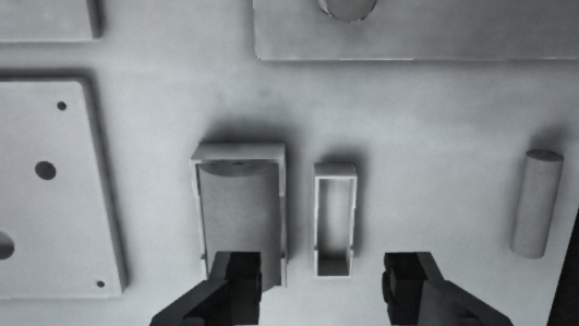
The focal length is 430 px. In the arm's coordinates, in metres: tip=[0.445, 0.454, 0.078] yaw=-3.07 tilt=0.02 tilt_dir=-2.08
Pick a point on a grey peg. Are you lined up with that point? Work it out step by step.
Grey peg: at (351, 4)
Where the gripper would land: (315, 201)
Offset right in the image: about 0.007 m
Offset up in the image: about 0.084 m
Image right, in the arm's axes = (cos(yaw), sin(yaw)) = (cos(-3.07), sin(-3.07)) = (-0.997, -0.072)
Image up, in the arm's axes = (-sin(yaw), cos(yaw)) = (0.072, -0.997)
Move = offset right * image right + offset up * image up = 0.007 * (-0.997, -0.072) + 0.084 * (0.072, -0.997) = (-0.001, -0.084) m
Goal = tip + move = (0.445, 0.454) + (-0.001, -0.084) = (0.444, 0.370) m
Distance to move = sqrt((-0.001)^2 + (-0.084)^2) = 0.084 m
Lined up (within 0.02 m)? 0.084 >= 0.02, so no
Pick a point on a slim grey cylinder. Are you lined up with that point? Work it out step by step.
Slim grey cylinder: at (538, 210)
Where the gripper would land: (315, 201)
Offset right in the image: about 0.100 m
Offset up in the image: about -0.004 m
Image right, in the arm's axes = (cos(yaw), sin(yaw)) = (cos(-3.07), sin(-3.07)) = (-0.997, -0.072)
Image up, in the arm's axes = (-sin(yaw), cos(yaw)) = (0.072, -0.997)
Move = offset right * image right + offset up * image up = 0.100 * (-0.997, -0.072) + (-0.004) * (0.072, -0.997) = (-0.100, -0.003) m
Goal = tip + move = (0.445, 0.454) + (-0.100, -0.003) = (0.345, 0.451) m
Distance to move = sqrt((-0.100)^2 + (-0.003)^2) = 0.100 m
Lined up (within 0.02 m)? 0.100 >= 0.02, so no
